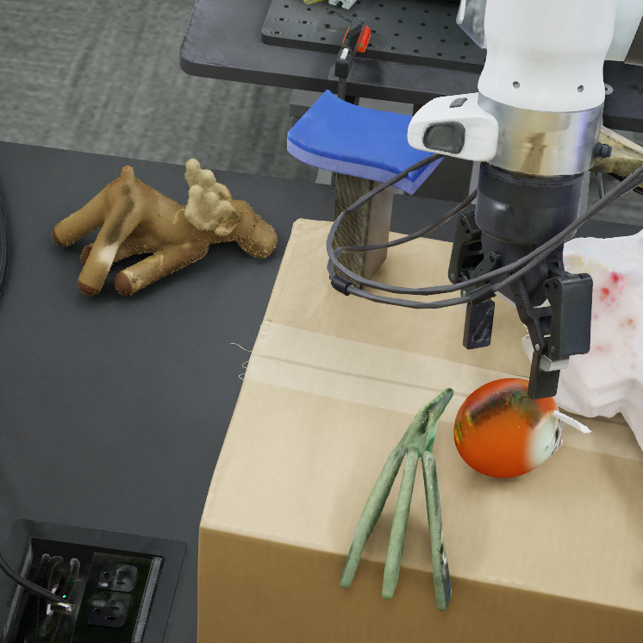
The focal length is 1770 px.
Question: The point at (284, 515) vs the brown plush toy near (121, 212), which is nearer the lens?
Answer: The point at (284, 515)

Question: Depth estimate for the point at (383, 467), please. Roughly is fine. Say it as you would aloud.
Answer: One hundred twenty-seven centimetres

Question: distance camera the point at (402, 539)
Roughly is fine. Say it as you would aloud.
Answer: One hundred twenty-six centimetres

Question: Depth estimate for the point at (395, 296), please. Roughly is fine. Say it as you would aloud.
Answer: One hundred forty-seven centimetres

